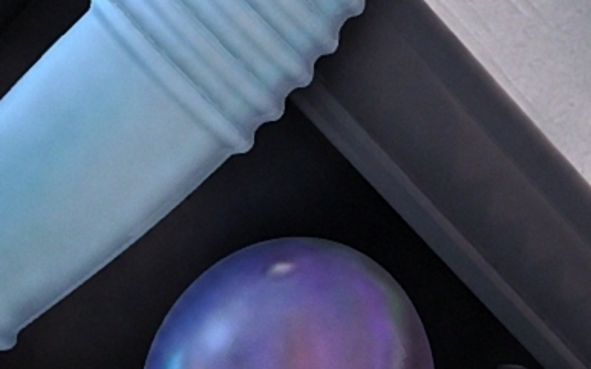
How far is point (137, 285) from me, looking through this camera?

17.4 cm

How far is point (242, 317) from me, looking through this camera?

13.8 cm

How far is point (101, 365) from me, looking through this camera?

17.7 cm

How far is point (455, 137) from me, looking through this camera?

13.7 cm

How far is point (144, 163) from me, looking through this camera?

12.0 cm

